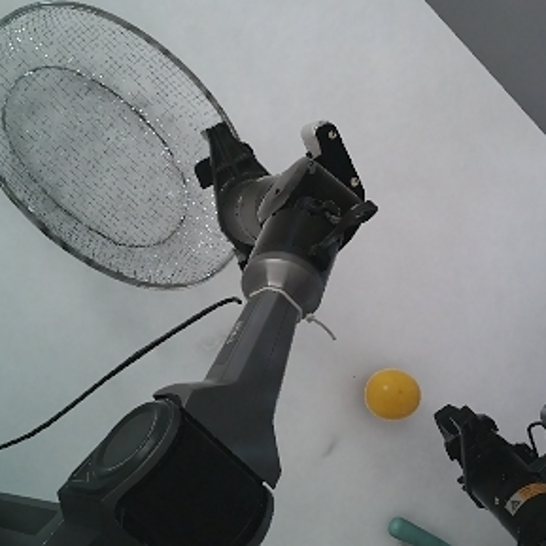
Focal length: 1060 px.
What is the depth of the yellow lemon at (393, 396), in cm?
119.7
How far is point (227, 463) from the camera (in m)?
0.613
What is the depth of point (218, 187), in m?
0.917
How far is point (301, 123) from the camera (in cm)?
119.6
